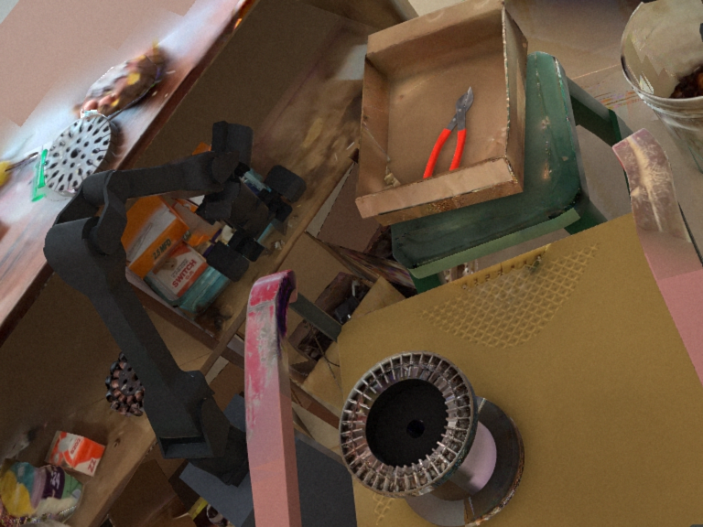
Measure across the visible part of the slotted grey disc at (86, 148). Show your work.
Actual size ≈ 12.4 cm
Edge pixels: (48, 187), (112, 123)
Size in pixels = √((112 − 48)² + (187 − 123)²) = 91 px
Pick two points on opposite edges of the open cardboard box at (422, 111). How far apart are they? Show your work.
Actual size ≈ 23.9 cm
Edge pixels: (361, 110), (525, 115)
Size in pixels = √((525 − 361)² + (115 − 110)²) = 164 px
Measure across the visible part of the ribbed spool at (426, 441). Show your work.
Actual size ≈ 21.4 cm
Edge pixels: (358, 378), (500, 510)
Size in pixels = √((500 − 358)² + (510 − 378)²) = 194 px
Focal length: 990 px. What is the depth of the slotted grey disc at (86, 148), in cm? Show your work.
Depth = focal length × actual size ÷ size in pixels = 990 × 12.4 ÷ 91 = 134.9 cm
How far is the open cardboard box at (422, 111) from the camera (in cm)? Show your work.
Depth = focal length × actual size ÷ size in pixels = 990 × 23.9 ÷ 164 = 144.3 cm
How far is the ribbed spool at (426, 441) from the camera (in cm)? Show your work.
Depth = focal length × actual size ÷ size in pixels = 990 × 21.4 ÷ 194 = 109.2 cm
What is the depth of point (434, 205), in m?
1.34
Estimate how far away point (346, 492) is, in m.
1.42
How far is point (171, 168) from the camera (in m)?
1.28
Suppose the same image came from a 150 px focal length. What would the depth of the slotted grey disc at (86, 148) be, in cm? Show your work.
Depth = focal length × actual size ÷ size in pixels = 150 × 12.4 ÷ 91 = 20.4 cm
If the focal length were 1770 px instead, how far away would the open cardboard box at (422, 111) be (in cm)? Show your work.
Depth = focal length × actual size ÷ size in pixels = 1770 × 23.9 ÷ 164 = 257.9 cm
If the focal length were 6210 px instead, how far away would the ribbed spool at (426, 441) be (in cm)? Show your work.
Depth = focal length × actual size ÷ size in pixels = 6210 × 21.4 ÷ 194 = 685.0 cm
